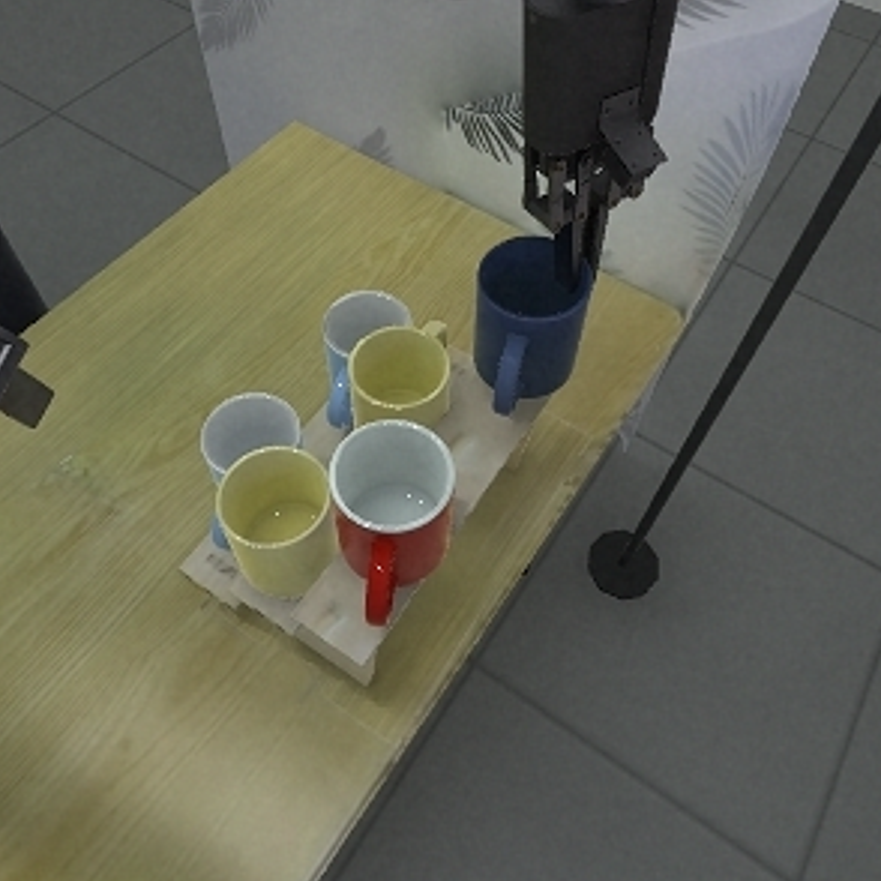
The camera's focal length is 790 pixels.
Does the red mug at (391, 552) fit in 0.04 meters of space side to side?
no

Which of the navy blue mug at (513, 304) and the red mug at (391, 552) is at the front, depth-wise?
red mug

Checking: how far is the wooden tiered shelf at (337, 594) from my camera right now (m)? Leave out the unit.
0.550

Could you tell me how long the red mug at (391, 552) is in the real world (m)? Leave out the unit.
0.120

